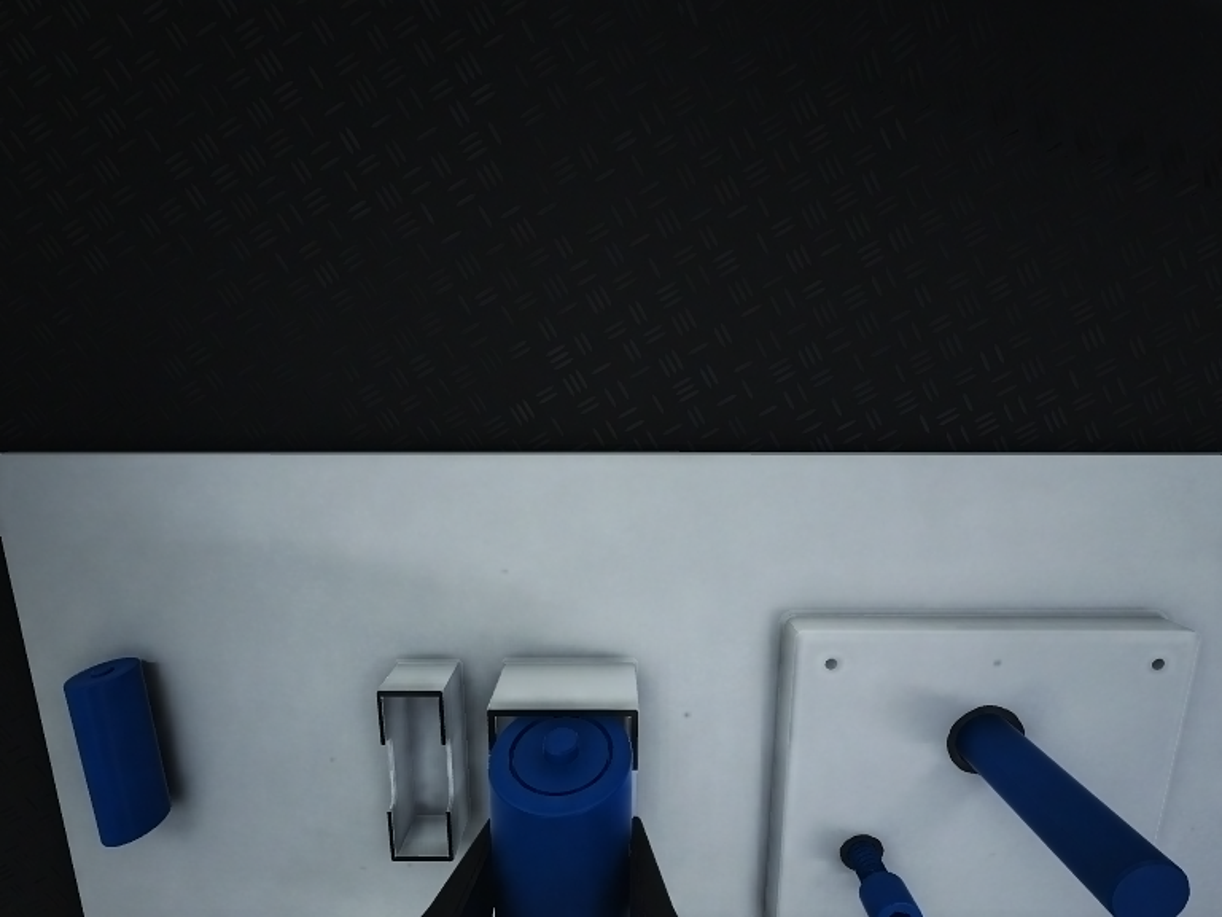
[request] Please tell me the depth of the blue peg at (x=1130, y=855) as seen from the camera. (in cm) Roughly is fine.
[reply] 9cm.
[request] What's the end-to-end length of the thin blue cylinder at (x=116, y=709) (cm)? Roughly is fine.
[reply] 5cm.
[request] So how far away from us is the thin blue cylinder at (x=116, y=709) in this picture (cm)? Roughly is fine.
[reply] 13cm.
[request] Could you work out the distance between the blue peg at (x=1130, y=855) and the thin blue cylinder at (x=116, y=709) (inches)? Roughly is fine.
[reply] 10in.
